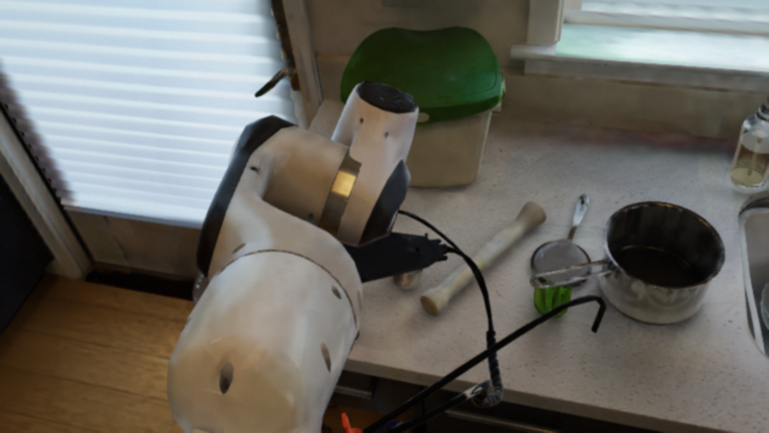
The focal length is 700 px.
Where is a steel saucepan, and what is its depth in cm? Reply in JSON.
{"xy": [663, 252], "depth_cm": 115.3}
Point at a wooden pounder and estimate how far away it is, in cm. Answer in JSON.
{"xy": [526, 220], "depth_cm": 119.1}
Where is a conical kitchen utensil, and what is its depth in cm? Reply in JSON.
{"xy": [561, 252], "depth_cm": 110.5}
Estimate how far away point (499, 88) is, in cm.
115.4
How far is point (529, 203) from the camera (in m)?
1.208
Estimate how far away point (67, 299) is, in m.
2.412
